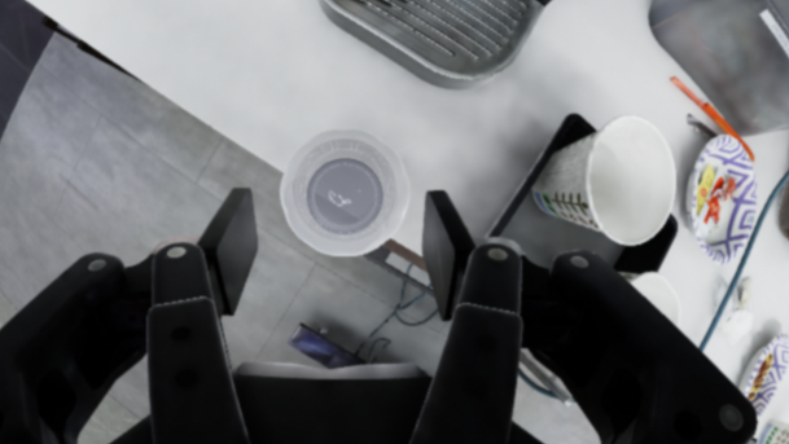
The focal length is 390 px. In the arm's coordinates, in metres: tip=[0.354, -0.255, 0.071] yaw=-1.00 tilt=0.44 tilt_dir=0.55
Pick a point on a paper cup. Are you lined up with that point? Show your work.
Paper cup: at (623, 188)
Going straight down, the gripper lands at: (340, 206)
Error right in the image ~ 0.233 m
Error up in the image ~ 0.004 m
Image right, in the arm's axes = (cos(yaw), sin(yaw)) = (cos(-1.00), sin(-1.00)) = (0.540, -0.841)
Image up, in the arm's axes = (-sin(yaw), cos(yaw)) = (0.841, 0.540)
Move = error right * image right + error up * image up = 0.233 * (0.540, -0.841) + 0.004 * (0.841, 0.540) = (0.129, -0.194) m
New position = tip + move = (0.354, -0.255) + (0.129, -0.194) = (0.483, -0.449) m
Distance to move = sqrt(0.129**2 + (-0.194)**2) = 0.233 m
Lined up (within 0.02 m)? 0.233 >= 0.02, so no
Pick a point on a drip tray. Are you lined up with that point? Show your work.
Drip tray: at (486, 30)
Going straight down, the gripper lands at: (340, 206)
Error right in the image ~ 0.119 m
Error up in the image ~ 0.139 m
Image right, in the arm's axes = (cos(yaw), sin(yaw)) = (cos(-1.00), sin(-1.00)) = (0.540, -0.841)
Image up, in the arm's axes = (-sin(yaw), cos(yaw)) = (0.841, 0.540)
Move = error right * image right + error up * image up = 0.119 * (0.540, -0.841) + 0.139 * (0.841, 0.540) = (0.181, -0.025) m
New position = tip + move = (0.354, -0.255) + (0.181, -0.025) = (0.535, -0.280) m
Distance to move = sqrt(0.181**2 + (-0.025)**2) = 0.183 m
Lined up (within 0.02 m)? 0.183 >= 0.02, so no
